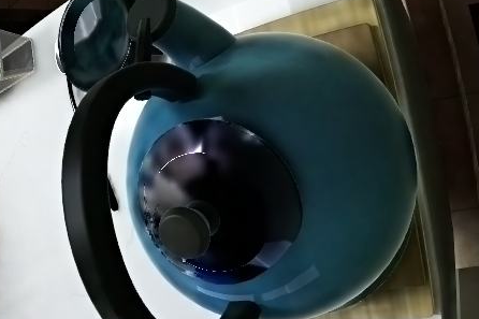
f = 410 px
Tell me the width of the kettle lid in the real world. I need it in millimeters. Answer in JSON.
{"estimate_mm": 93}
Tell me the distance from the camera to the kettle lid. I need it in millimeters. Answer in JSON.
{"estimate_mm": 209}
